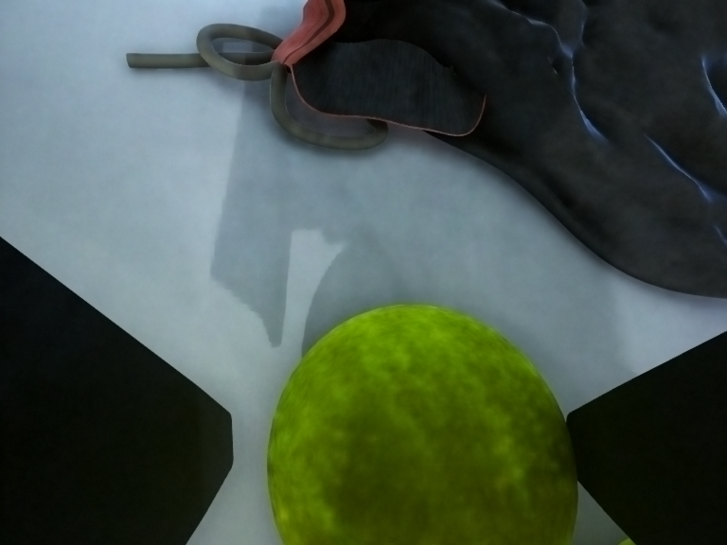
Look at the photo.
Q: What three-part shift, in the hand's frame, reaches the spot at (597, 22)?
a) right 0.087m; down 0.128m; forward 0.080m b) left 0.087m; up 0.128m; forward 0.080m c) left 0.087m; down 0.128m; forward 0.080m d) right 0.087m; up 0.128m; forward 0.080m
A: d
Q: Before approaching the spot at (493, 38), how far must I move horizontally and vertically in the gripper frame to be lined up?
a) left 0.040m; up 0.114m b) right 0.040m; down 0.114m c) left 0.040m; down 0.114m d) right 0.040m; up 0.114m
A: d
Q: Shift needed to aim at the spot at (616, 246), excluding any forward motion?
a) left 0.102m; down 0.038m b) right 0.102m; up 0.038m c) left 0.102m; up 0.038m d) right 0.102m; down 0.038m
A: b
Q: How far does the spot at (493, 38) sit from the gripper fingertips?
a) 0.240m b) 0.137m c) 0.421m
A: b
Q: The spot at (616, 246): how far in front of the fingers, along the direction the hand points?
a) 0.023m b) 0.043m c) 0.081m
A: c
